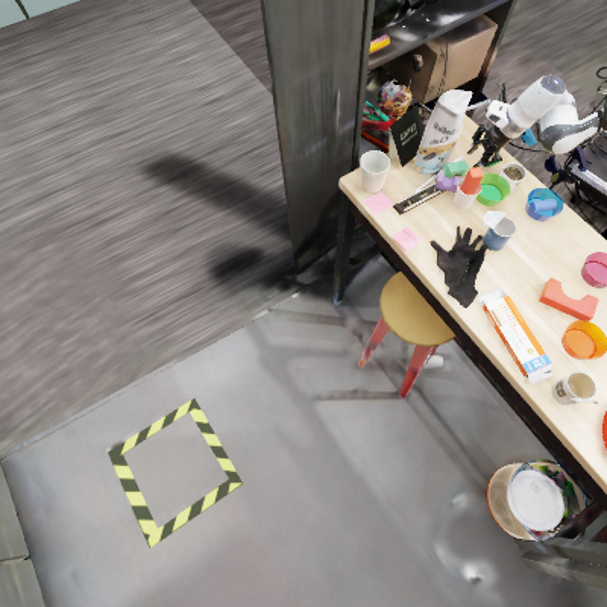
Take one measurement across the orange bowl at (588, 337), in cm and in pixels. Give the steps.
True size ≈ 11.5 cm
Edge pixels: (584, 320), (584, 359)
Apparent size = 359 − 320 = 39 px
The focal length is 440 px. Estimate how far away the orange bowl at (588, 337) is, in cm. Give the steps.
Depth = focal length × true size ÷ apparent size = 440 × 11.5 ÷ 39 = 129.7 cm
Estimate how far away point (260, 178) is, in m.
2.881
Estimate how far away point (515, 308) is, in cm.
131.9
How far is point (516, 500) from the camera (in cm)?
179.1
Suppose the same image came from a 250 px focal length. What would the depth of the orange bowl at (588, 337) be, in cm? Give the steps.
Depth = focal length × true size ÷ apparent size = 250 × 11.5 ÷ 39 = 73.7 cm
